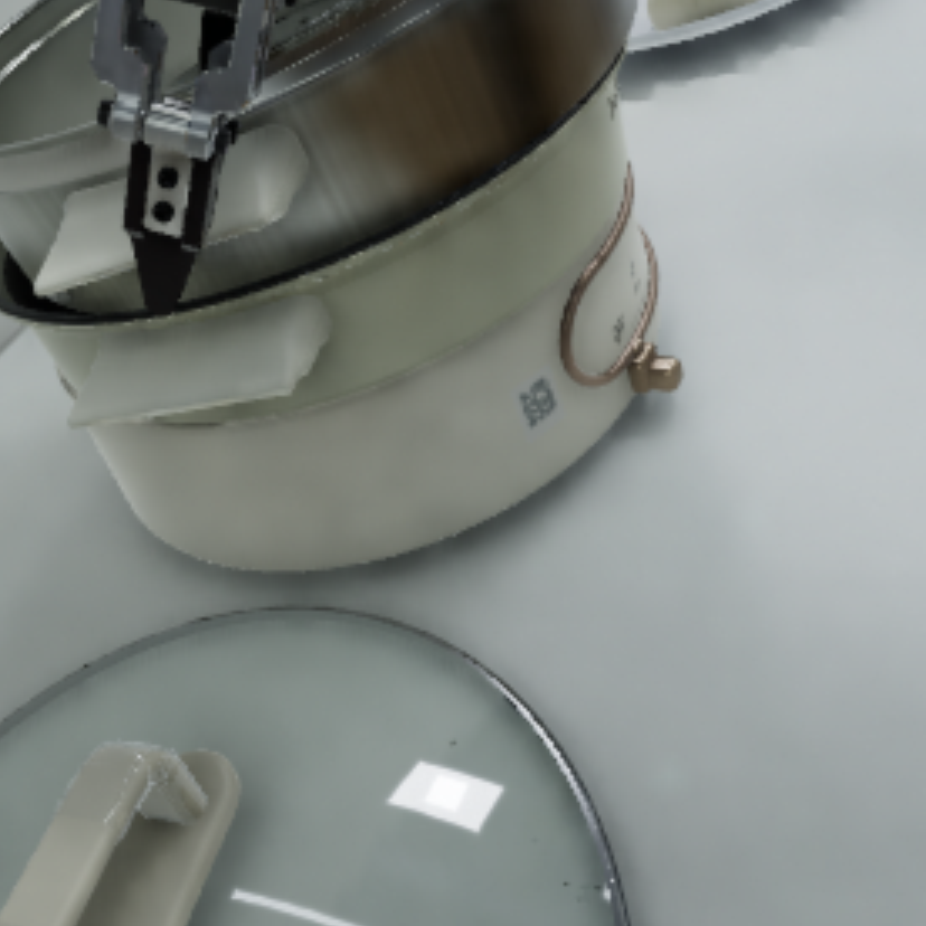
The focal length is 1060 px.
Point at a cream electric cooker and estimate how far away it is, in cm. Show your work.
Pixel: (528, 233)
Endpoints: (43, 345), (626, 175)
Apparent span = sqrt((626 - 43)^2 + (345 - 175)^2) = 607 px
Real span: about 23.3 cm
Distance = focal length * real span / apparent span = 1060 * 23.3 / 607 = 40.7 cm
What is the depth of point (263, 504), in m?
0.415
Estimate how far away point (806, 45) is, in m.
0.669
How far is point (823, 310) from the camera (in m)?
0.460
